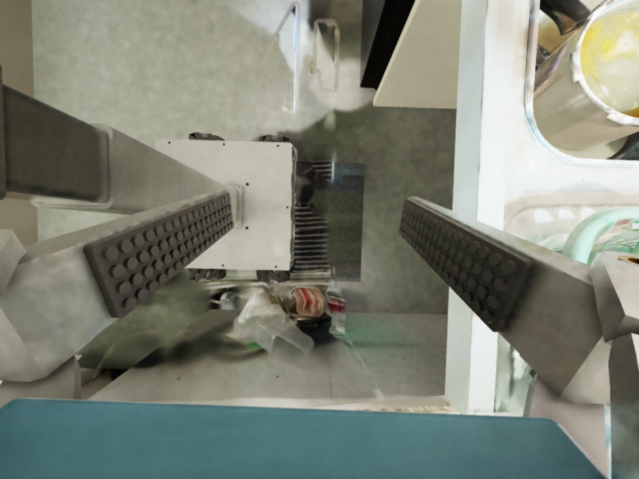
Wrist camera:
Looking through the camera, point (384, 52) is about 92 centimeters away.
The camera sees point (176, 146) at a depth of 90 centimeters.
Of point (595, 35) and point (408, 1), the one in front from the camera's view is point (595, 35).
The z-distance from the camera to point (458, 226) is 7 centimeters.
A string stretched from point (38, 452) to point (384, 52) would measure 126 centimeters.
